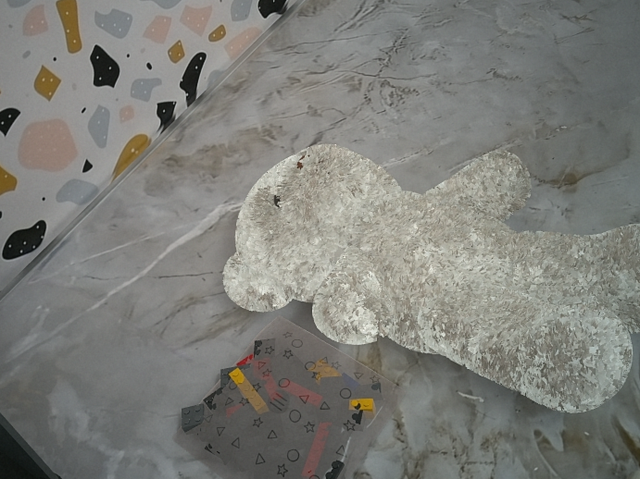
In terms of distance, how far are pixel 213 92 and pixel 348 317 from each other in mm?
440

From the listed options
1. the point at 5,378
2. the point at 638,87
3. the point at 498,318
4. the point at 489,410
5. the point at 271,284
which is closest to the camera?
the point at 498,318

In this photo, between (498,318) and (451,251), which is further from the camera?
(451,251)

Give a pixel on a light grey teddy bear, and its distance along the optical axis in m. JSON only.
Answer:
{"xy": [574, 346], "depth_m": 0.470}

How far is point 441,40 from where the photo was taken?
0.84 meters

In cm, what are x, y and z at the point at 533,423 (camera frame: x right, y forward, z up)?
(13.8, 53.5, -11.9)

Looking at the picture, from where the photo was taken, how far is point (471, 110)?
0.76 metres

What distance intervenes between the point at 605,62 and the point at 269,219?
0.37 m

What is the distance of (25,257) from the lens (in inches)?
30.58

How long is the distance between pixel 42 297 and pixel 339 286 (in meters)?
0.32

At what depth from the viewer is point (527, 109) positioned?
2.427 feet

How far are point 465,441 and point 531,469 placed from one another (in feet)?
0.15

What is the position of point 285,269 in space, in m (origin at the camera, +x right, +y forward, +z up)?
(-0.025, 0.596, -0.022)

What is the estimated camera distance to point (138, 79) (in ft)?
2.72

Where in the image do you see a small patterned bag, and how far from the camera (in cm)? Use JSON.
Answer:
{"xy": [304, 414], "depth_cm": 55.4}

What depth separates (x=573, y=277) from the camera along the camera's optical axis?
0.54m

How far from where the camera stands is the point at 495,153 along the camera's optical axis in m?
0.62

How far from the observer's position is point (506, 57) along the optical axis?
79.7 cm

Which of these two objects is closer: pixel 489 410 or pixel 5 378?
pixel 489 410
